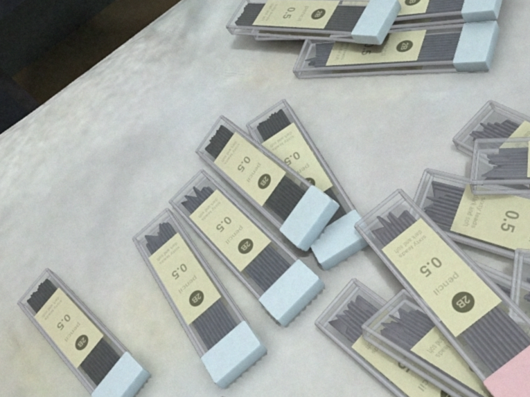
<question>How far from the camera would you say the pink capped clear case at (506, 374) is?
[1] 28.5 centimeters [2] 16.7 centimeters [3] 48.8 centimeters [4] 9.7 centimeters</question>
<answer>[2]</answer>
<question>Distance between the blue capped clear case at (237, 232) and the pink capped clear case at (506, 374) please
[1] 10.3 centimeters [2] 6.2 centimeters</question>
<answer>[1]</answer>
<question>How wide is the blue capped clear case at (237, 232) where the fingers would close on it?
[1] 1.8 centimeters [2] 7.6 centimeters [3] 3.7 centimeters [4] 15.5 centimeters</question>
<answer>[1]</answer>
